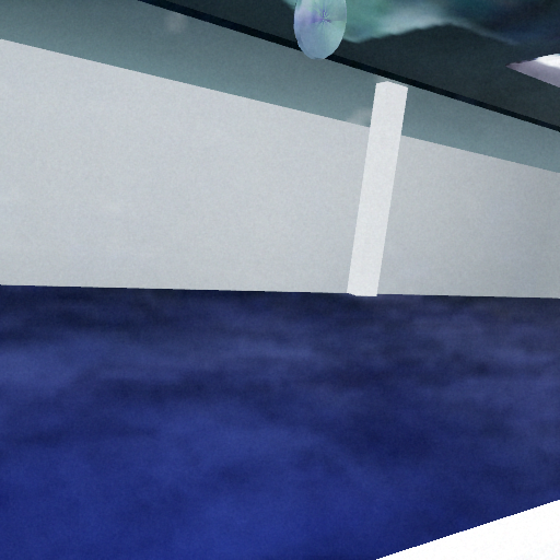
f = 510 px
1. how far apart the spot at pixel x=153, y=504 and the spot at pixel x=264, y=407
Measure in millimeters. Use a full sentence.
Between the spot at pixel x=153, y=504 and the spot at pixel x=264, y=407, the distance is 133 mm.
2. I need to know: is the spot at pixel x=339, y=101 over 2000 mm from the camera? (Y/N)
N
3. Is the spot at pixel x=261, y=322 or the spot at pixel x=264, y=407 the nearer one? Use a full sentence.
Looking at the spot at pixel x=261, y=322 and the spot at pixel x=264, y=407, the camera sits closer to the spot at pixel x=264, y=407.
4. How far into the scene is the spot at pixel x=393, y=487, counting from the camera, in millimeters? Use a full sentence.
The camera's distance to the spot at pixel x=393, y=487 comes out to 268 mm.
5. What is the depth value of the spot at pixel x=136, y=353, in millimeters? Use a full sentence.
Relative to the camera, the spot at pixel x=136, y=353 sits at a depth of 433 mm.
6. Camera-wise, the spot at pixel x=3, y=321 or the spot at pixel x=153, y=504, which is closer? Use a full sentence.
Between the spot at pixel x=3, y=321 and the spot at pixel x=153, y=504, the one closer to the camera is the spot at pixel x=153, y=504.
